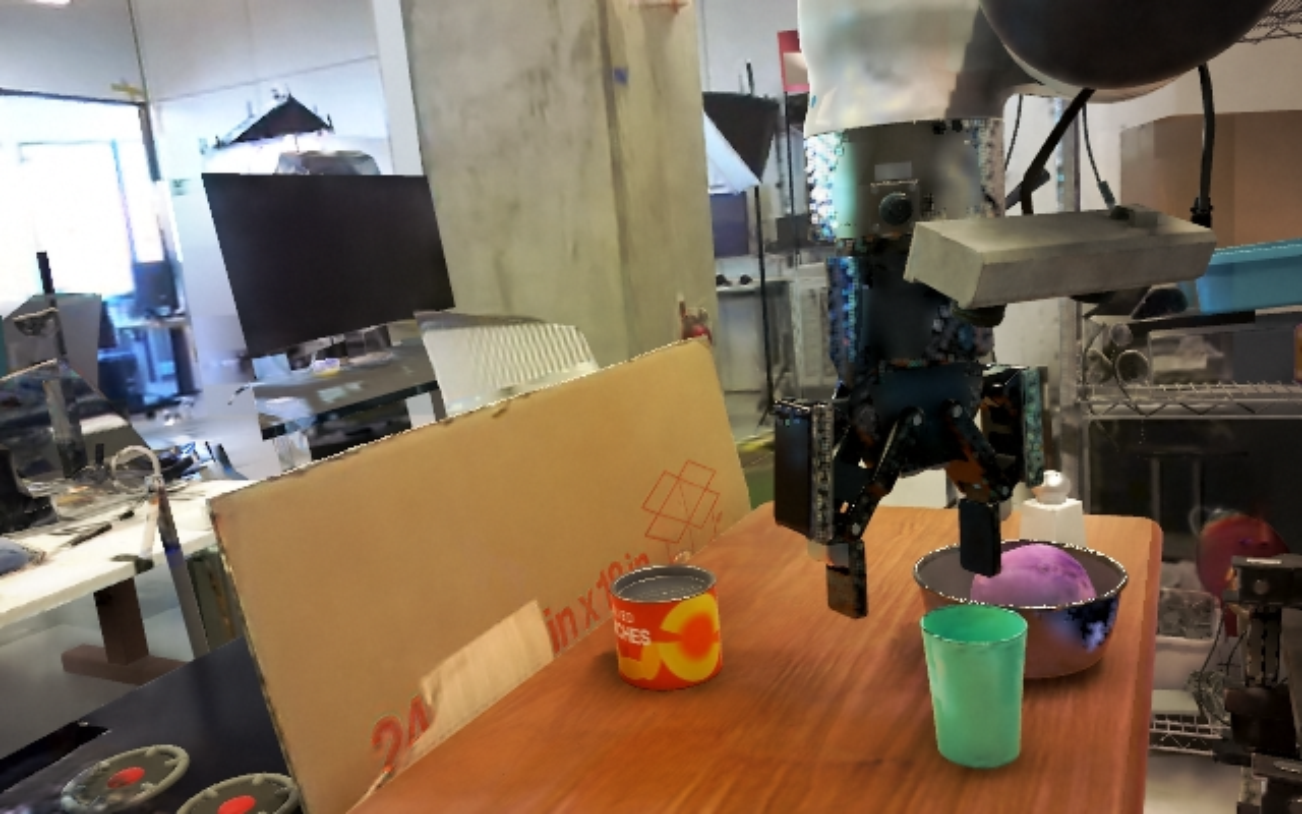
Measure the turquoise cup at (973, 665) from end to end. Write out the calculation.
Real size ≈ 7.8 cm
Edge pixels: (973, 604), (973, 768)
Size in pixels = 768 − 604 = 164 px
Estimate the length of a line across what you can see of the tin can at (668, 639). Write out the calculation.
Real size ≈ 6.2 cm
Edge pixels: (616, 645), (719, 634)
Size in pixels = √((719 − 616)² + (645 − 634)²) = 104 px
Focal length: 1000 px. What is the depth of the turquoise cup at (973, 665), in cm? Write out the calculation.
Distance from the camera = focal length × real size / size in pixels = 1000 × 7.8 / 164 = 47.6 cm
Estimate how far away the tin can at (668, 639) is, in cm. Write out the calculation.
Distance from the camera = focal length × real size / size in pixels = 1000 × 6.2 / 104 = 59.6 cm
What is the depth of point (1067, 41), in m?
0.324
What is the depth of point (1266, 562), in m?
0.611
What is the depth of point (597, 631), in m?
0.691
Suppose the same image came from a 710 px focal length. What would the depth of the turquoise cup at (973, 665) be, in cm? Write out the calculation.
Distance from the camera = focal length × real size / size in pixels = 710 × 7.8 / 164 = 33.8 cm
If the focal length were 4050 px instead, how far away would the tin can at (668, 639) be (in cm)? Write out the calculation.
Distance from the camera = focal length × real size / size in pixels = 4050 × 6.2 / 104 = 241.4 cm
